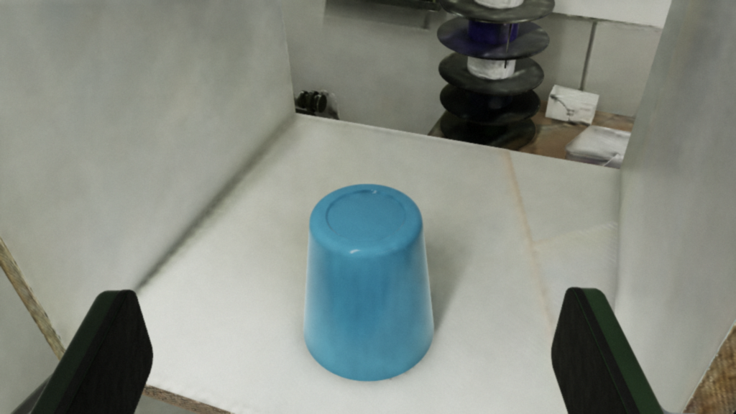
The distance from the camera to the blue cup seen at column 381, row 340 is 293 millimetres.
From the camera's viewpoint, the farther of the spool seen at column 498, row 47 and the spot at pixel column 442, row 92 is the spot at pixel column 442, row 92.
In this image, the depth of the small white carton seen at column 583, row 112 is roughly 1219 millimetres.
From the look of it, the spot at pixel column 111, row 254 is 338 millimetres from the camera.
